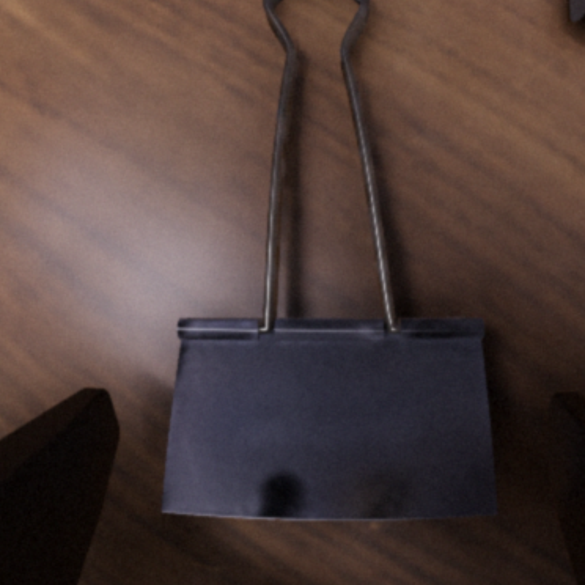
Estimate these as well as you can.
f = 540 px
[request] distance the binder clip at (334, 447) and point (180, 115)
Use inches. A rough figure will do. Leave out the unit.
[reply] 3
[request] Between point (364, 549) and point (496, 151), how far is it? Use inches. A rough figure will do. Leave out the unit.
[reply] 3
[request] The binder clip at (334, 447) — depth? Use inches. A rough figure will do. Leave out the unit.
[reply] 3
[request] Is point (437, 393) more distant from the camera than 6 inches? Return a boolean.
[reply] False
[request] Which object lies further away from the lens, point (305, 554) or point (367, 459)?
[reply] point (305, 554)
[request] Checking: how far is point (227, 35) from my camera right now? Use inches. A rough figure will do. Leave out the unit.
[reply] 4
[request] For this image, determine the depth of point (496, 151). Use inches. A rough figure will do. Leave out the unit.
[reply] 4
